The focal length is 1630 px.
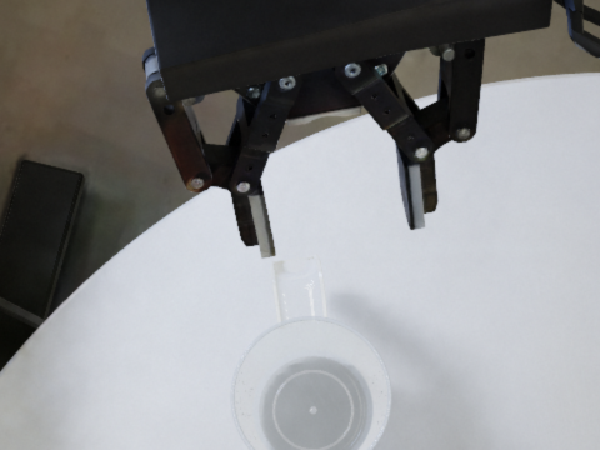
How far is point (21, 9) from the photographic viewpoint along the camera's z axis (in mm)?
1748

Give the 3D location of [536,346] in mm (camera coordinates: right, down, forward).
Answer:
(135, 69, 930)

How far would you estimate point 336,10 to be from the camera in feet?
1.739

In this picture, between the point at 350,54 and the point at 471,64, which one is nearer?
the point at 350,54

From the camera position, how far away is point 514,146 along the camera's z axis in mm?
953

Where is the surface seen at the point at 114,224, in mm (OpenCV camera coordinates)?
(-193, -1, 1698)

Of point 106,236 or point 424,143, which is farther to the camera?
point 106,236

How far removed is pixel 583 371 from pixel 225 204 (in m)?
0.226

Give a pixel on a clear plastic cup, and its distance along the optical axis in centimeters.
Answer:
(306,359), 92.9 centimeters

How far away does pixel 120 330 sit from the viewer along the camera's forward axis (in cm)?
93.7

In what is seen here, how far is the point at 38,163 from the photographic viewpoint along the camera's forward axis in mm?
1632

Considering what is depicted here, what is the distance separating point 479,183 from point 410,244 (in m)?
0.054

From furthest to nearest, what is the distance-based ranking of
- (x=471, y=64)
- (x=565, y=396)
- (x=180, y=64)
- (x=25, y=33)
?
(x=25, y=33)
(x=565, y=396)
(x=471, y=64)
(x=180, y=64)

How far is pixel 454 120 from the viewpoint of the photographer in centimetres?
66.7

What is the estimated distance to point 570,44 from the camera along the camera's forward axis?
172.5cm

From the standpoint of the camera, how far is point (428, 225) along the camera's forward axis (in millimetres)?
945

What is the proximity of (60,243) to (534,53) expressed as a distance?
21.07 inches

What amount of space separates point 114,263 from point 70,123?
79.9cm
